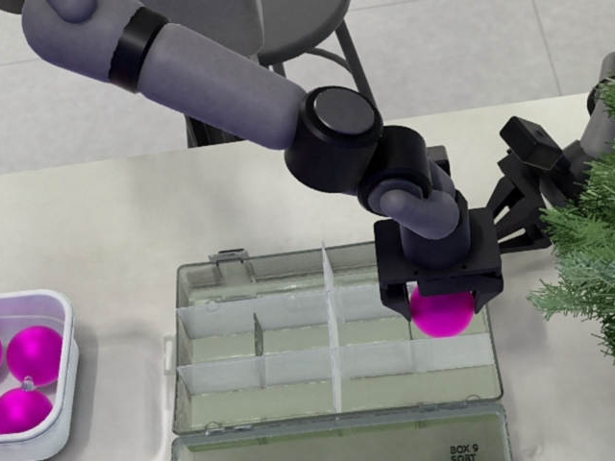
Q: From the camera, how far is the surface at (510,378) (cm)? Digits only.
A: 109.3
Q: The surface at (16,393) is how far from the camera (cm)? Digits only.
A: 108.8
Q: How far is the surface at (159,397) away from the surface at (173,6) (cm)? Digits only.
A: 40.7
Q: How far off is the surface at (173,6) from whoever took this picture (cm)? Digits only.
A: 124.3
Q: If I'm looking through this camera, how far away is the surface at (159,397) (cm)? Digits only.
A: 113.3
